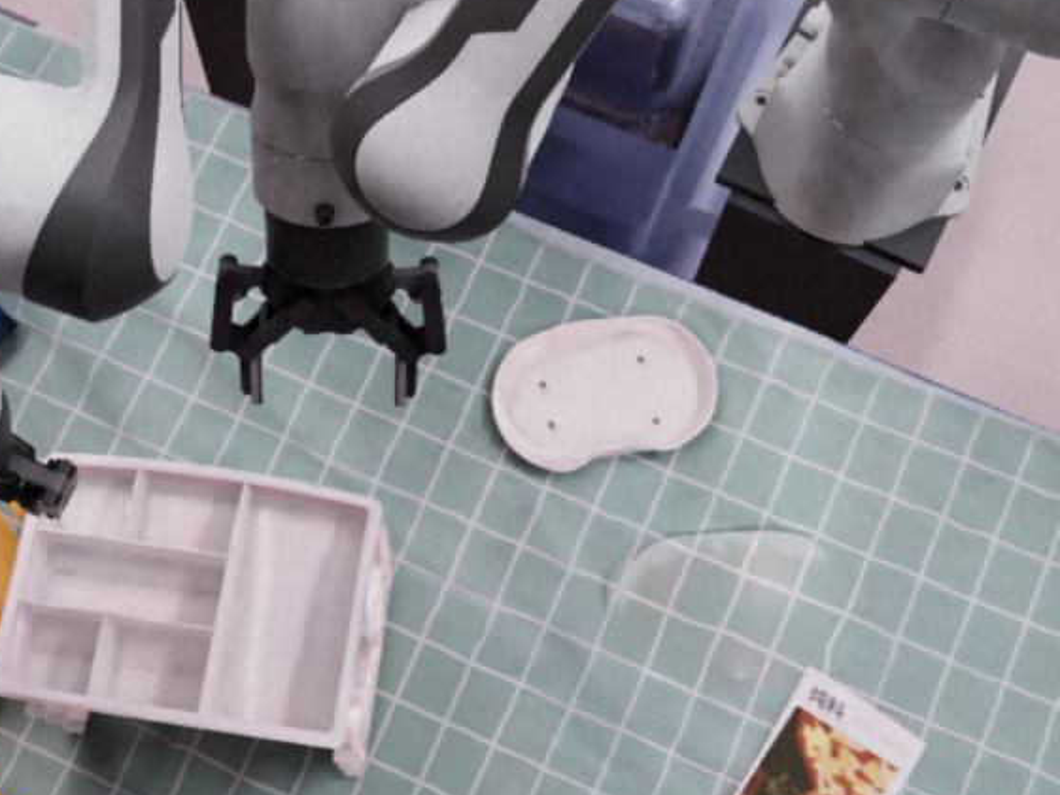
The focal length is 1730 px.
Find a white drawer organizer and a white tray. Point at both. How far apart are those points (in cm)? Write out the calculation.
White drawer organizer: at (269, 580), depth ≈ 107.8 cm
White tray: at (541, 405), depth ≈ 129.2 cm
Gap across the image ≈ 22.2 cm
Depth gap = 129.2 − 107.8 = 21.4 cm
Distance = √(gap across the image² + depth gap²) = √(22.2² + 21.4²) = 30.8 cm
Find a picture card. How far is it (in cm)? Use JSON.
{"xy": [822, 731], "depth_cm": 121.2}
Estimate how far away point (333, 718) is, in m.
1.05
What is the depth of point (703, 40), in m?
1.47
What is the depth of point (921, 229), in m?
1.30
